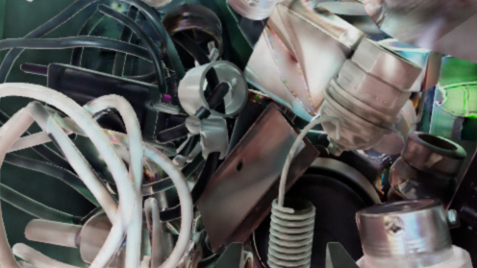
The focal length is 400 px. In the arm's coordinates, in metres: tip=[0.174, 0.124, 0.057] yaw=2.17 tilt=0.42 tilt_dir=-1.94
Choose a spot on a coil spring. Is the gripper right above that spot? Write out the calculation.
Coil spring: at (294, 232)
Where the gripper would land: (304, 220)
Error right in the picture ~ -0.003 m
Error up in the picture ~ -0.005 m
Picture right, in the arm's axes = (cos(yaw), sin(yaw)) = (cos(2.17), sin(2.17)) = (-0.564, 0.826)
Picture up, in the arm's axes = (-sin(yaw), cos(yaw)) = (-0.826, -0.564)
Move = error right * picture right + error up * picture up = -0.003 * (-0.564, 0.826) + (-0.005) * (-0.826, -0.564) = (0.006, 0.000) m
New position = tip + move = (0.174, 0.124) + (0.006, 0.000) = (0.180, 0.124) m
Length of the move = sqrt(0.006**2 + 0.000**2) = 0.006 m
Lined up (within 0.02 m)? 0.006 < 0.02, so yes
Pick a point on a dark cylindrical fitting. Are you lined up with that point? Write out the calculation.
Dark cylindrical fitting: at (432, 156)
Where the gripper would land: (304, 220)
Error right in the picture ~ 0.051 m
Error up in the picture ~ 0.025 m
Picture right, in the arm's axes = (cos(yaw), sin(yaw)) = (cos(2.17), sin(2.17)) = (-0.564, 0.826)
Picture up, in the arm's axes = (-sin(yaw), cos(yaw)) = (-0.826, -0.564)
Move = error right * picture right + error up * picture up = 0.051 * (-0.564, 0.826) + 0.025 * (-0.826, -0.564) = (-0.049, 0.028) m
New position = tip + move = (0.174, 0.124) + (-0.049, 0.028) = (0.125, 0.152) m
Length of the move = sqrt((-0.049)**2 + 0.028**2) = 0.056 m
Lined up (within 0.02 m)? 0.056 >= 0.02, so no
